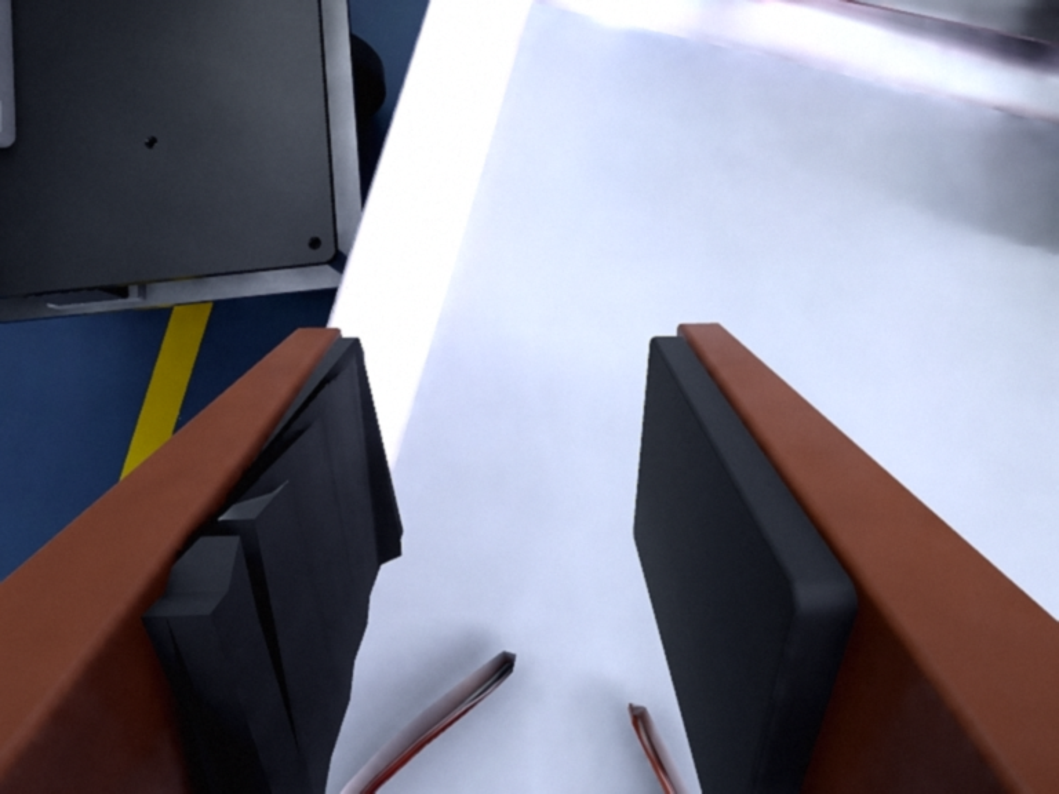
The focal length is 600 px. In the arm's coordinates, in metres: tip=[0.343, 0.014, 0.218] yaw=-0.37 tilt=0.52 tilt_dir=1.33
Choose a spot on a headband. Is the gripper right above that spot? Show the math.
Headband: pixel (390, 764)
Going straight down, the gripper lands at: (548, 435)
Gap right in the image: about -0.044 m
Gap up in the image: about -0.087 m
Image right, in the arm's axes = (cos(yaw), sin(yaw)) = (cos(-0.37), sin(-0.37)) = (0.932, -0.362)
Image up, in the arm's axes = (-sin(yaw), cos(yaw)) = (0.362, 0.932)
Move = gap right * image right + gap up * image up = -0.044 * (0.932, -0.362) + (-0.087) * (0.362, 0.932) = (-0.073, -0.065) m
Goal = tip + move = (0.343, 0.014) + (-0.073, -0.065) = (0.270, -0.051) m
Distance to move = sqrt((-0.073)^2 + (-0.065)^2) = 0.098 m
Lined up (within 0.02 m)? 0.098 >= 0.02, so no
